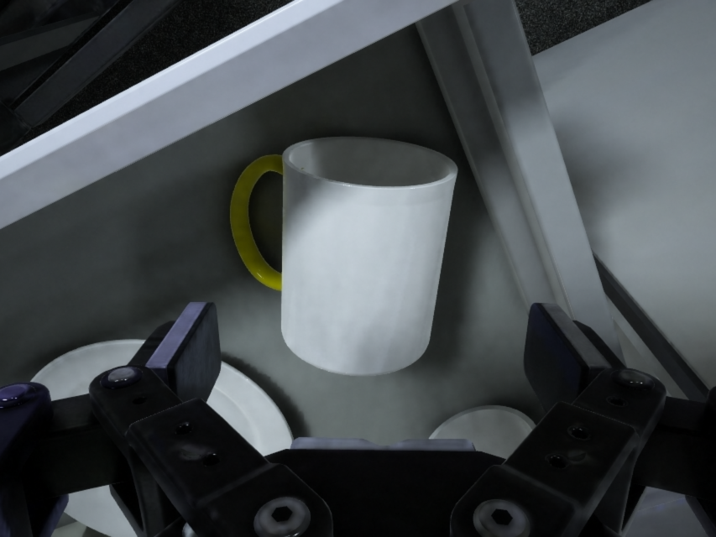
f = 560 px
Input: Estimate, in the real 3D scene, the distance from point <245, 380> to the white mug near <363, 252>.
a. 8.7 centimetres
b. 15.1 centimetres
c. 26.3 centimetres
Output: b
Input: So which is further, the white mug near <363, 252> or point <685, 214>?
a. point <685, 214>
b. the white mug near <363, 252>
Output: a
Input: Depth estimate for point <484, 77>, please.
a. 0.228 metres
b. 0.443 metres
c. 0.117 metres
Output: a
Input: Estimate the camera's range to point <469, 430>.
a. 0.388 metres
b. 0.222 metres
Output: a
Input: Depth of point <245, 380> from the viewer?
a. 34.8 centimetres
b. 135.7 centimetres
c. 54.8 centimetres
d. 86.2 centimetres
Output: a
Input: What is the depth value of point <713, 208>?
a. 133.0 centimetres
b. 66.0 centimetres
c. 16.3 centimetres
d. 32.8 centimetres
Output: d
